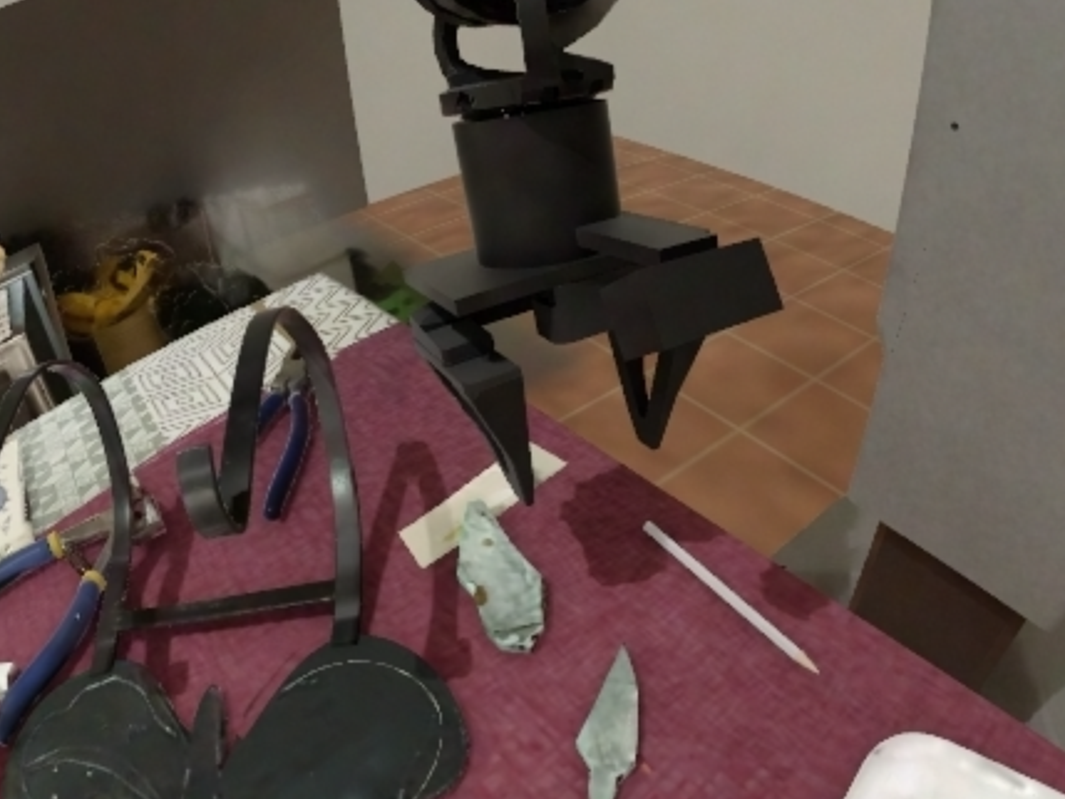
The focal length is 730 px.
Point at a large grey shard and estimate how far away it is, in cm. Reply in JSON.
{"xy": [520, 611], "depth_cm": 36.2}
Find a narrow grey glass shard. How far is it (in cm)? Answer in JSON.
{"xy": [614, 728], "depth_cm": 31.3}
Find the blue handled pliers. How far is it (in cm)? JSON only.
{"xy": [40, 666], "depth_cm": 31.2}
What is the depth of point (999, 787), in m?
0.268
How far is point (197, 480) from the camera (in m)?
0.200
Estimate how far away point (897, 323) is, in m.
0.366
